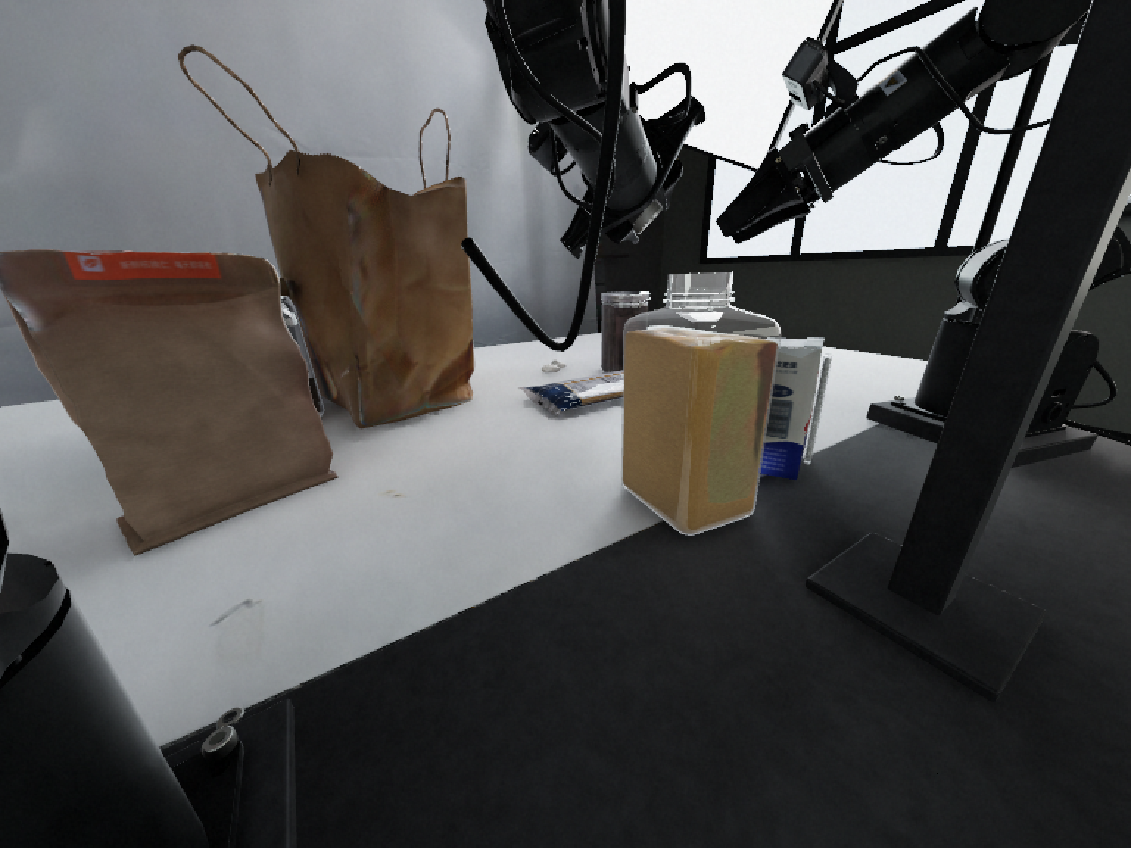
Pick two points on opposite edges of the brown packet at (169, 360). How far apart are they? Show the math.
Physical span ≈ 17.5 cm
Opposite edges: (127, 250), (230, 517)
Span in pixels = √((230 - 127)² + (517 - 250)²) = 286 px
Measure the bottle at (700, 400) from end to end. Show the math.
Physical span ≈ 14.8 cm
Opposite edges: (698, 532), (703, 274)
Span in pixels = √((703 - 698)² + (532 - 274)²) = 258 px
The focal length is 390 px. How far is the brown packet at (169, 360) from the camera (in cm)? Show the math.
Depth = focal length · physical span / span in pixels = 390 · 17.5 / 286 = 23.9 cm
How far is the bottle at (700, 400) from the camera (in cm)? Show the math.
Depth = focal length · physical span / span in pixels = 390 · 14.8 / 258 = 22.4 cm
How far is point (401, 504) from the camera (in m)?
0.285
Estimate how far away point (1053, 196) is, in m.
0.126
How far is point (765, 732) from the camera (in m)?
0.139
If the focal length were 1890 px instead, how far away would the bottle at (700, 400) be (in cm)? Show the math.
Depth = focal length · physical span / span in pixels = 1890 · 14.8 / 258 = 108.4 cm
